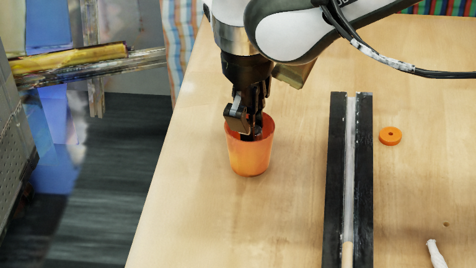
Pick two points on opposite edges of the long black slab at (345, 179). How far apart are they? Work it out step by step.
Physical size ≈ 6.7 cm
Opposite edges: (326, 179), (373, 179)
Size in pixels = 373 - 326 = 47 px
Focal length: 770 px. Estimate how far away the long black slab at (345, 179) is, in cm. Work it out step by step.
Depth = focal length · physical size / size in pixels = 770 · 6.7 / 47 = 109.8 cm
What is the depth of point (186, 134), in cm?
128.0
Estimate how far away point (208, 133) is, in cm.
128.0
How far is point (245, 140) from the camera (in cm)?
115.6
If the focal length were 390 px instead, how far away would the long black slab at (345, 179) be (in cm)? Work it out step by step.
Depth = focal length · physical size / size in pixels = 390 · 6.7 / 47 = 55.6 cm
